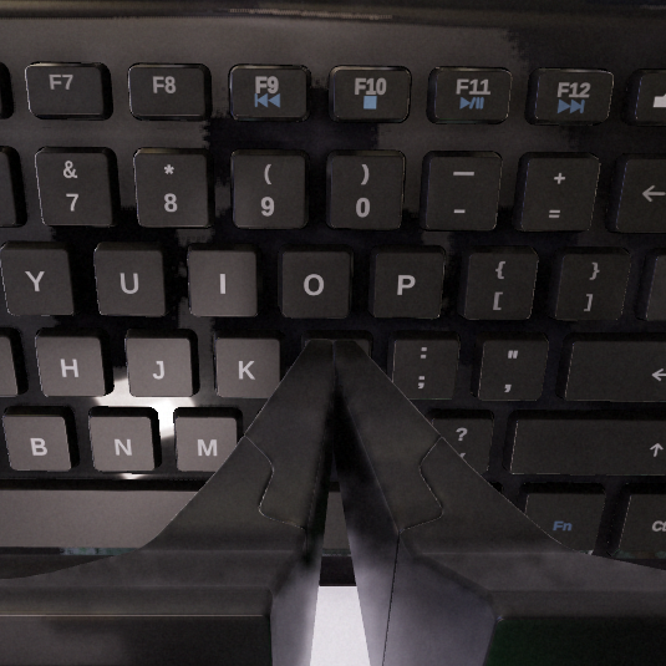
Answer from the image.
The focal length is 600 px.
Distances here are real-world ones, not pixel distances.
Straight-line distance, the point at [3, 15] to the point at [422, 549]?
Approx. 11.5 centimeters.
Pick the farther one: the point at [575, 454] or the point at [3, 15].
The point at [575, 454].
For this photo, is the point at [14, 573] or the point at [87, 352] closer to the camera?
The point at [87, 352].
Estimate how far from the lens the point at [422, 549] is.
Approx. 6.2 centimeters.
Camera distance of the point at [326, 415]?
Approx. 8.7 centimeters.
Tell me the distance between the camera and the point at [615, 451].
Approx. 14.1 centimeters.
